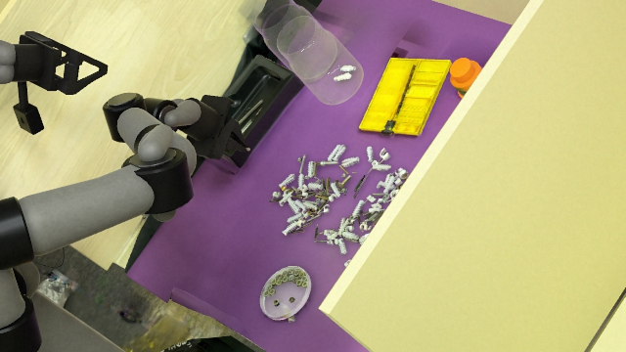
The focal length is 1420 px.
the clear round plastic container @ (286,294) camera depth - 7.3 feet
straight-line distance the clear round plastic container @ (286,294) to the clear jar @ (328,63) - 1.3 feet
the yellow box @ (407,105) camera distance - 7.5 feet
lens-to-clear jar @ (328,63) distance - 7.6 feet
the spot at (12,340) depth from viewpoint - 6.0 feet
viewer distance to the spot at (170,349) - 11.2 feet
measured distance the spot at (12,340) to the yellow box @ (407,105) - 2.5 feet
